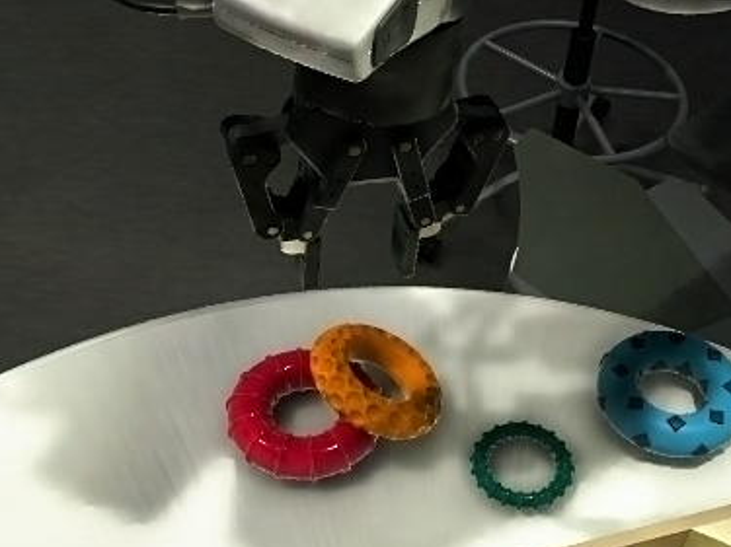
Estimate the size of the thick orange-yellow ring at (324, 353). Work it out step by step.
Real span ≈ 8.7 cm
Opposite edges: (319, 336), (432, 426)
Span in pixels = √((432 − 319)² + (426 − 336)²) = 144 px
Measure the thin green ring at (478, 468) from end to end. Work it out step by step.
Real span ≈ 6.3 cm
Opposite edges: (471, 465), (575, 465)
Span in pixels = 575 − 471 = 104 px
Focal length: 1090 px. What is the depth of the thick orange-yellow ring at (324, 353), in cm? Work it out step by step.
Distance from the camera = focal length × real span / span in pixels = 1090 × 8.7 / 144 = 65.9 cm
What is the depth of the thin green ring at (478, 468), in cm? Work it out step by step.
Distance from the camera = focal length × real span / span in pixels = 1090 × 6.3 / 104 = 66.0 cm
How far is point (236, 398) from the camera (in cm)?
65.9
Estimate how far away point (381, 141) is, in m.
0.522
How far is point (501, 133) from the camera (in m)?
0.540
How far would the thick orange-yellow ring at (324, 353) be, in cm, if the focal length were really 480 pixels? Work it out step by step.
Distance from the camera = focal length × real span / span in pixels = 480 × 8.7 / 144 = 29.0 cm
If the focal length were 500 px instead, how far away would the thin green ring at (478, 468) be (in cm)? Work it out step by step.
Distance from the camera = focal length × real span / span in pixels = 500 × 6.3 / 104 = 30.3 cm
